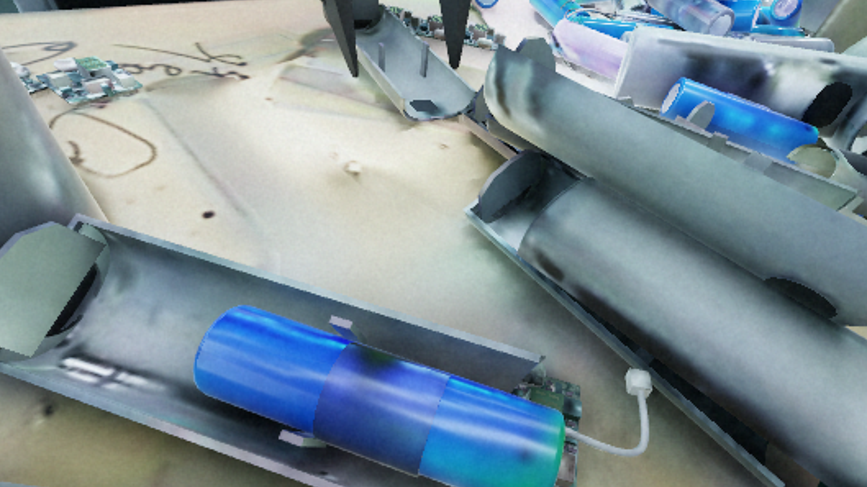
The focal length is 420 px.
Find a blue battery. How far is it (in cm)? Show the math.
Pixel: (377, 384)
Edges: (193, 378), (643, 452)
Span in pixels = sqrt((643 - 193)^2 + (452 - 378)^2) = 456 px
True span: about 7.9 cm
Depth = focal length * true span / span in pixels = 420 * 7.9 / 456 = 7.3 cm
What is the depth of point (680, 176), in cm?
8.7
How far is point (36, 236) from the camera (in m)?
0.08
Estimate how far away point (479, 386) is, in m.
0.07
